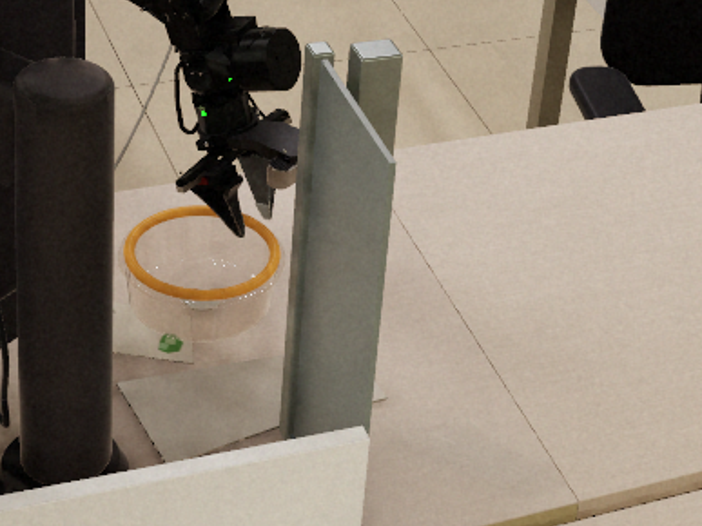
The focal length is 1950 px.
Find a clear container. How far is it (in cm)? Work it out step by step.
Position in the image: (209, 258)
Edges: (121, 273), (282, 273)
Span in the image = 282 - 121 = 161 px
True span ≈ 15.7 cm
Distance = focal length · true span / span in the image = 1950 · 15.7 / 161 = 190.2 cm
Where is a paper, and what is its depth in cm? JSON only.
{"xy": [227, 407], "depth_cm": 184.7}
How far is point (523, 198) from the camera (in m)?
2.213
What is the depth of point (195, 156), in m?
3.512
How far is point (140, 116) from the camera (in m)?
3.587
